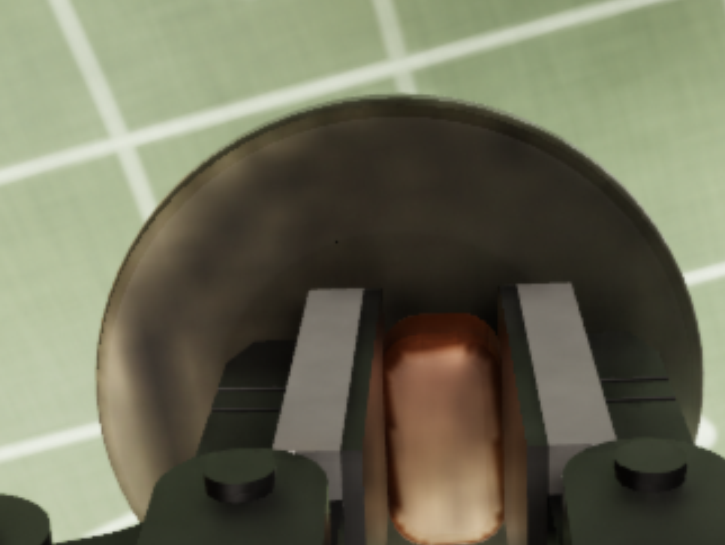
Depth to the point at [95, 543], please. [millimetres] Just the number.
119
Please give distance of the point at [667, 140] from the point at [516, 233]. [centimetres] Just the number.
10.9
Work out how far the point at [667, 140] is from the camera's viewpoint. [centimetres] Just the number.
25.7
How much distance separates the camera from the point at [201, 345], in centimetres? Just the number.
15.9
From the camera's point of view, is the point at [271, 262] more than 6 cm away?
Yes.
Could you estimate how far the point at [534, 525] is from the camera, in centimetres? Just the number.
12.3
